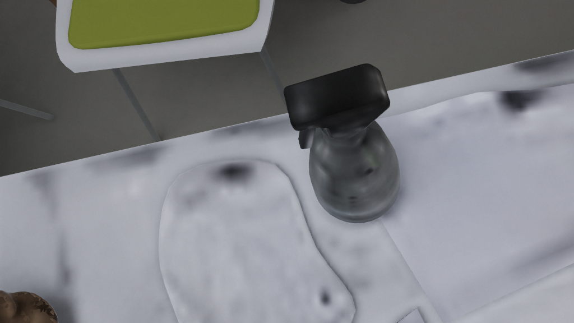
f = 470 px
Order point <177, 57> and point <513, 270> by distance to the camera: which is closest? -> point <513, 270>
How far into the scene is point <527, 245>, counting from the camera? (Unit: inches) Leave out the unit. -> 16.4
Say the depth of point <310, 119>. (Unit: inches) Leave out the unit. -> 10.8
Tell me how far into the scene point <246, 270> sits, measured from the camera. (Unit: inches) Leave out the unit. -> 17.3
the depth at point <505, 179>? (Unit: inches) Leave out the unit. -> 17.2
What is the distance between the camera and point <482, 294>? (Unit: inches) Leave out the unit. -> 16.2
